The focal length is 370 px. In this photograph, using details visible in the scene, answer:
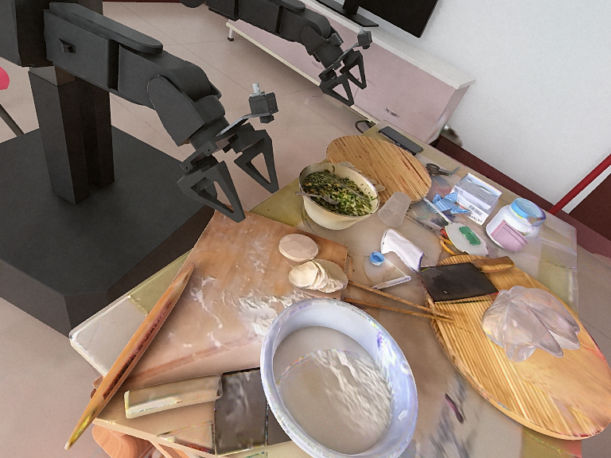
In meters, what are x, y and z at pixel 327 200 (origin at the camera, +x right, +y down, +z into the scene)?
(0.052, -0.067, 0.890)

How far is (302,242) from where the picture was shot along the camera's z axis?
80.2cm

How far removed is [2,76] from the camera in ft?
4.07

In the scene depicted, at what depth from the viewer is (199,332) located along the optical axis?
1.969ft

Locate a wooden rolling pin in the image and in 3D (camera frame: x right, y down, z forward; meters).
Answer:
(106, 387), at (-0.258, 0.205, 0.483)

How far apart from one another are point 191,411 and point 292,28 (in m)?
0.80

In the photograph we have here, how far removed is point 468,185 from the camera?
1.17 metres

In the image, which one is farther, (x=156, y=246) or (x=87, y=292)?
(x=156, y=246)

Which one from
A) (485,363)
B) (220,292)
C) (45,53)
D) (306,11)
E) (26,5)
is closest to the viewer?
(26,5)

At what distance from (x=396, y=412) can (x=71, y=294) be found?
0.75m

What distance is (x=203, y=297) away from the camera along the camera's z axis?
0.65 meters

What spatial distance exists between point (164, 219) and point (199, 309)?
0.55 meters

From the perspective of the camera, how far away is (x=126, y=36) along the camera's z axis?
45.4 cm

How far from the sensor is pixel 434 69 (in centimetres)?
206.8

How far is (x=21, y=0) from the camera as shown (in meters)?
0.44

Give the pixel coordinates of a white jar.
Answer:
(501, 227)

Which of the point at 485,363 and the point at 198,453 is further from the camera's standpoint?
the point at 485,363

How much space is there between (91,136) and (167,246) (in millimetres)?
354

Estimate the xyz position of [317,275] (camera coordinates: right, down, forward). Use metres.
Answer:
(0.024, 0.092, 0.734)
